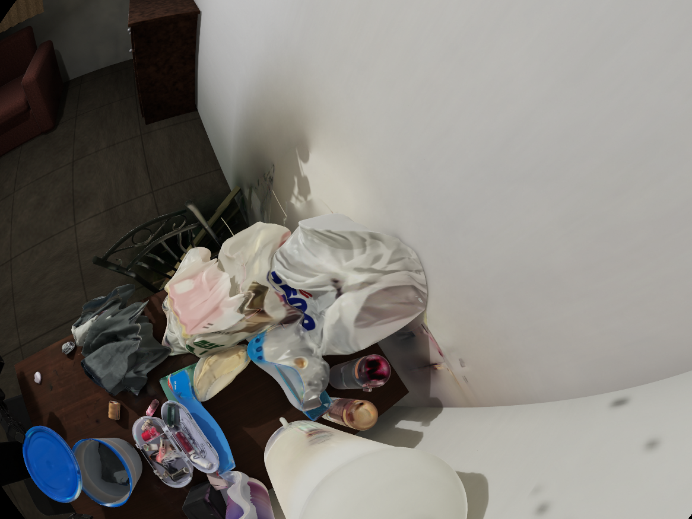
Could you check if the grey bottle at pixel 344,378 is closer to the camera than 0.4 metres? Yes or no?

No.

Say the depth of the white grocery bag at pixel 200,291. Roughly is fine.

0.64 metres.

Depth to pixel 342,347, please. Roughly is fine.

0.62 metres.

